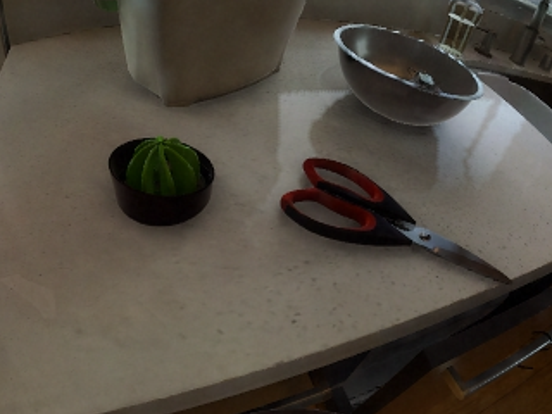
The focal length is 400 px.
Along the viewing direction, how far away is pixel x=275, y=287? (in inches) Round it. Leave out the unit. 11
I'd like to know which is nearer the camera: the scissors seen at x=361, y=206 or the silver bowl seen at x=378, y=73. scissors
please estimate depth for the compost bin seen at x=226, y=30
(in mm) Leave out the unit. 377
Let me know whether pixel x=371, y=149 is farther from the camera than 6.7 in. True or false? True
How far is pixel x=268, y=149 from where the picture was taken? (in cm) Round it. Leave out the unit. 39
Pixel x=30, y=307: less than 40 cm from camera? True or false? True
